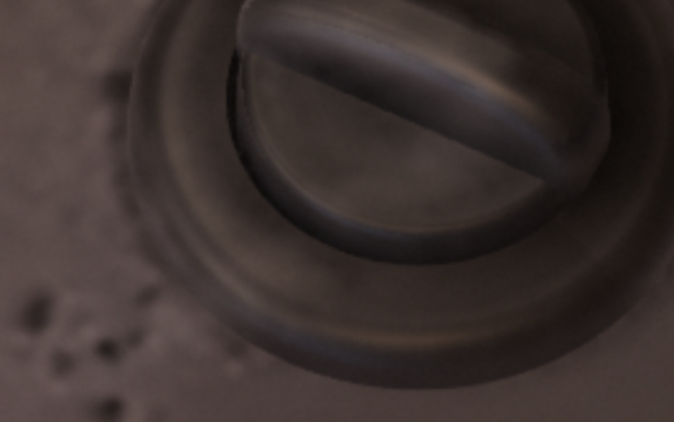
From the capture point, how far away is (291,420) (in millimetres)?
479

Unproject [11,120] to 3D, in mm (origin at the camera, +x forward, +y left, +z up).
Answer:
(494, 31, 9)

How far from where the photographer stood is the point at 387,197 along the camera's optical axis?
1.568ft

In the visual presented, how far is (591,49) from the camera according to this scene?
0.485m

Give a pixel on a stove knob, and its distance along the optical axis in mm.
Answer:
(395, 54), 476 mm

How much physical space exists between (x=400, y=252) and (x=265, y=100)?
0.063 feet

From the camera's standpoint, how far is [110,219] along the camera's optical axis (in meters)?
0.489

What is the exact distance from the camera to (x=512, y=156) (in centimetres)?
47.8

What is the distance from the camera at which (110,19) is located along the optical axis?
0.500 meters

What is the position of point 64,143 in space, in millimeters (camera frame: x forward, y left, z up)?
(493, 26, 6)

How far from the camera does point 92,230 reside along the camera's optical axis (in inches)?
19.24

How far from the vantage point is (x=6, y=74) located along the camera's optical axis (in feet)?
1.630
